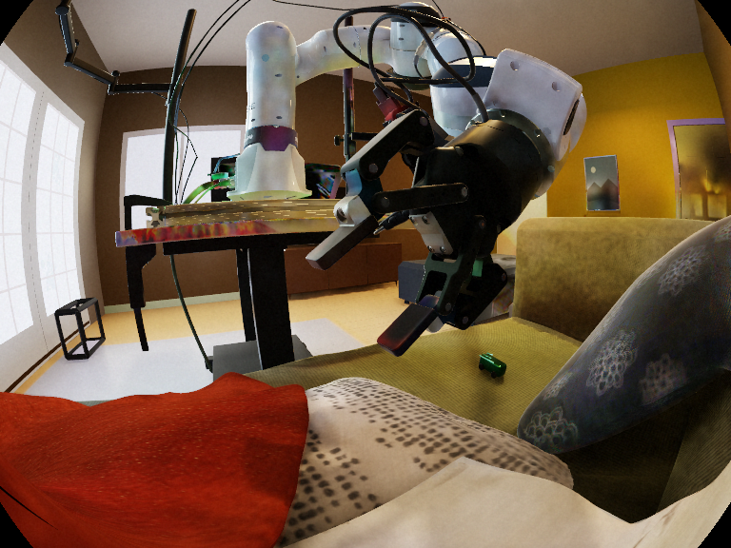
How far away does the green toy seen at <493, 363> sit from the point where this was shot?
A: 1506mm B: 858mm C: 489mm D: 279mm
C
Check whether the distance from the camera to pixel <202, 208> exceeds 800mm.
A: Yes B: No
B
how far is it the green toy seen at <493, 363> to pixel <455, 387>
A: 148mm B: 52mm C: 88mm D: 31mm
C
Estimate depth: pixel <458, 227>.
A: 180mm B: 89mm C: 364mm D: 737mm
A
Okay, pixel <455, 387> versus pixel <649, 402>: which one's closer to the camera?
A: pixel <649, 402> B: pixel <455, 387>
A
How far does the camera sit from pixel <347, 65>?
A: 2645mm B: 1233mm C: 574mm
C
